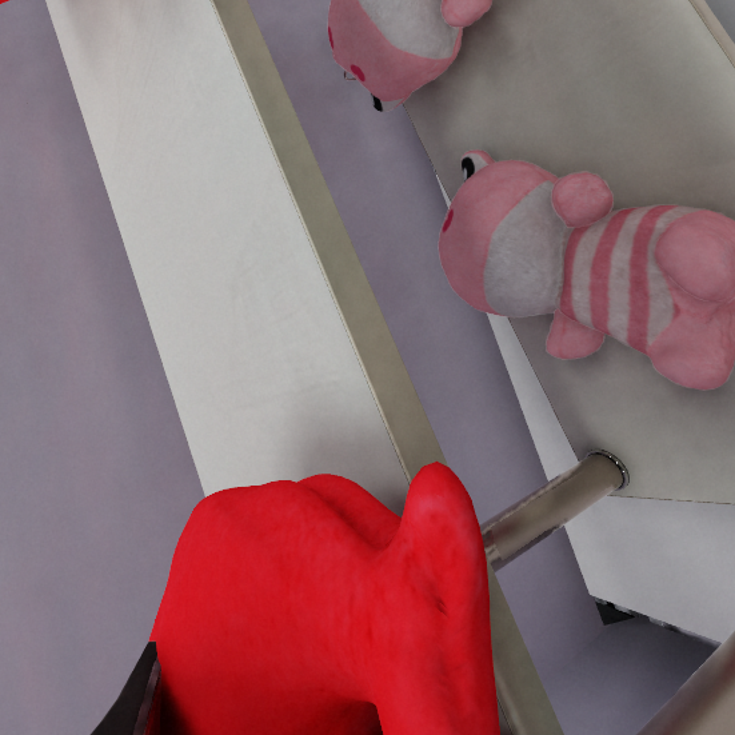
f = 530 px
Question: Which sits closer to the camera, the point at (431, 440) or the point at (660, 668), in this frame?
Answer: The point at (431, 440)

Question: For this image, is the camera closer to the point at (436, 87) or not, when compared with the point at (634, 590)?
Answer: Yep

Question: If you stretched a string from the point at (660, 668) straight to the point at (104, 175), how long would it be in inches?
Answer: Roughly 24.1 inches

Question: If I drew a straight line from the point at (38, 110) to the point at (431, 440), how long would it be in inches?
Answer: Roughly 15.2 inches

